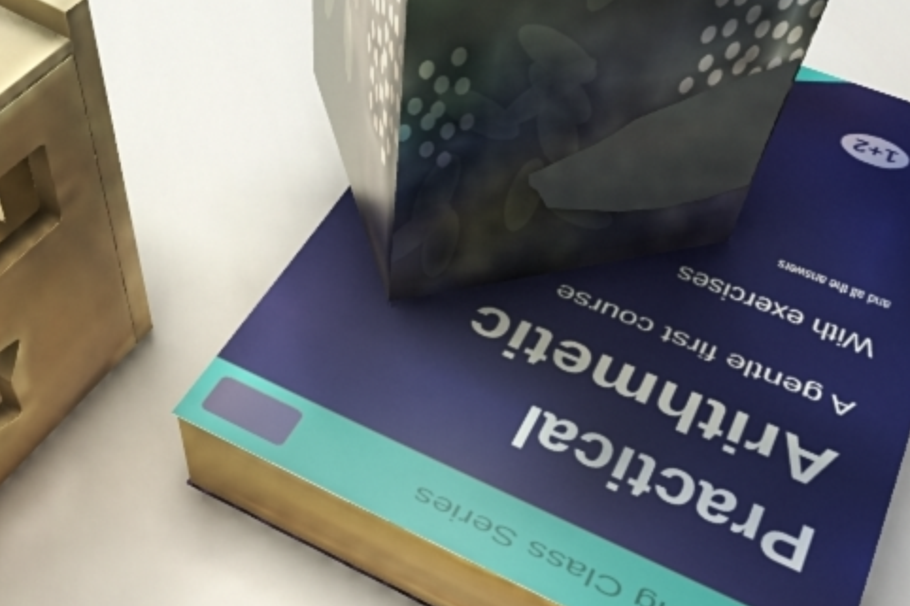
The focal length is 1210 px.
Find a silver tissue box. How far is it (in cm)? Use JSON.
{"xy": [618, 36], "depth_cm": 30.8}
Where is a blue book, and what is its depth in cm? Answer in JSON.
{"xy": [686, 572], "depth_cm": 31.9}
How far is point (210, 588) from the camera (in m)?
0.358
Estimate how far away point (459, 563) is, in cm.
32.7
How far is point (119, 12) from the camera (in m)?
0.523
